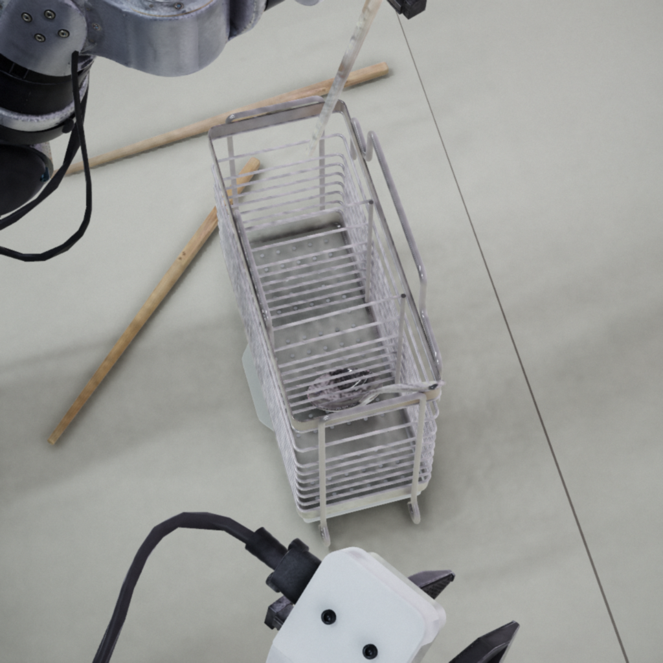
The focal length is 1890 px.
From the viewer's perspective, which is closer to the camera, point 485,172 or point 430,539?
point 430,539

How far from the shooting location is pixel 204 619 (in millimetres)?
1087

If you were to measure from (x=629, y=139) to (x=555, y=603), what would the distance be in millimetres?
336

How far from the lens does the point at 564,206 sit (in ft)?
4.034

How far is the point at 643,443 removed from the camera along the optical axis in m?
1.143

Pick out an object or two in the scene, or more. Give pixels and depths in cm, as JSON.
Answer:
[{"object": "silver wire basket", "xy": [377, 456], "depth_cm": 104.4}]

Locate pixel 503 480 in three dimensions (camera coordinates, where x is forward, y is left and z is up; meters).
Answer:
(1.131, -0.103, -0.089)

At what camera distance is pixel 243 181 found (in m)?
1.231

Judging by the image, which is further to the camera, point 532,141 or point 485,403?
point 532,141

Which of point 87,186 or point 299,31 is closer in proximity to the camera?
point 87,186

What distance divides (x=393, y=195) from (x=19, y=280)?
303mm

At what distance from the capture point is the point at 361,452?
3.393ft

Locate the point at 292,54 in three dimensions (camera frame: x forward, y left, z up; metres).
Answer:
(1.293, 0.026, 0.190)

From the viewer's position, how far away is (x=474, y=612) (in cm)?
108.9

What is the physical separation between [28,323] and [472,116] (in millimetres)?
327

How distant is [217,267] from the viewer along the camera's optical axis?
1.207 metres

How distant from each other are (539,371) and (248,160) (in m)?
0.244

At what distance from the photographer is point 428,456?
1066mm
